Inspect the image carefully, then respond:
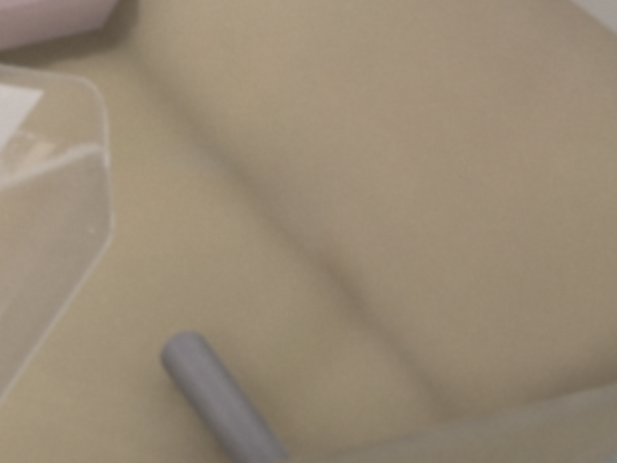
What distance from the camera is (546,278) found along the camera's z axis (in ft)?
1.296

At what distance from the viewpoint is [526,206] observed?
0.400 metres

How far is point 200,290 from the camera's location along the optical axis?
1.385 feet

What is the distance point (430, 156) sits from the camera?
0.415m

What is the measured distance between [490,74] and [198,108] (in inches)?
2.01

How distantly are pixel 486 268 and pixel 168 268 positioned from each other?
0.130ft

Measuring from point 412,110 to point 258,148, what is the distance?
27 millimetres

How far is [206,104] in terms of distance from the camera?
44.8 cm

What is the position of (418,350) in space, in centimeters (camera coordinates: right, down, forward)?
(1.1, 1.2, 41.0)

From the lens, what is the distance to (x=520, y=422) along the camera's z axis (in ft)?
1.120

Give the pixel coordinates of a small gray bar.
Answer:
(234, 412)

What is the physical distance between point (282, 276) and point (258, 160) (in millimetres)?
19

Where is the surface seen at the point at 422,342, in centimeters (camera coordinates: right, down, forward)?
(1.2, 1.1, 41.0)

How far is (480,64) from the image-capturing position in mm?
411

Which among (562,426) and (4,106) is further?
(4,106)

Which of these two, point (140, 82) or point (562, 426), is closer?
point (562, 426)

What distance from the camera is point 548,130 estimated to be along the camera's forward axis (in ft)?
1.311
